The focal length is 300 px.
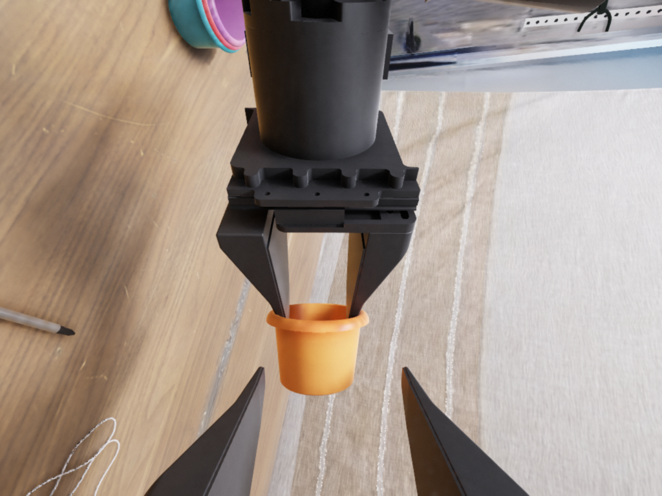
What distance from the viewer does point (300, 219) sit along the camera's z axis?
5.03 inches

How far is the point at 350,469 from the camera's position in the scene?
1.833 ft

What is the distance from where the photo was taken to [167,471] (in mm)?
104

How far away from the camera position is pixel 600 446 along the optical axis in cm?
48.4

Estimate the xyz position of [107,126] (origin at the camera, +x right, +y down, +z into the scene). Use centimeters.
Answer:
(-18.3, -9.9, 25.0)

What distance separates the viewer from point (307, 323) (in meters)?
0.156

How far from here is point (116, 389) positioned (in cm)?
27.4

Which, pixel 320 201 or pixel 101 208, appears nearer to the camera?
pixel 320 201

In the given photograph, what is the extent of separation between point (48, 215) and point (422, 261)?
61.7 centimetres

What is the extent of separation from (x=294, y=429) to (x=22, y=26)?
0.667 meters

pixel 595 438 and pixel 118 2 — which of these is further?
pixel 595 438

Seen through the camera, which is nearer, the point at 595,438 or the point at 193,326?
the point at 193,326

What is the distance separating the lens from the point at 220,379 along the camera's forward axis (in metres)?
0.416

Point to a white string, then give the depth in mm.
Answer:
[64,466], 234 mm

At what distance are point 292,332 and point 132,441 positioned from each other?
0.841ft

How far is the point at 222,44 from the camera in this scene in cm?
30.6

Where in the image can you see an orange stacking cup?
[330, 347]

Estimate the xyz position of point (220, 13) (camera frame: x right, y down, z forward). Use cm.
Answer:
(-12.0, -25.4, 33.1)

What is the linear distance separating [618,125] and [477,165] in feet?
1.003
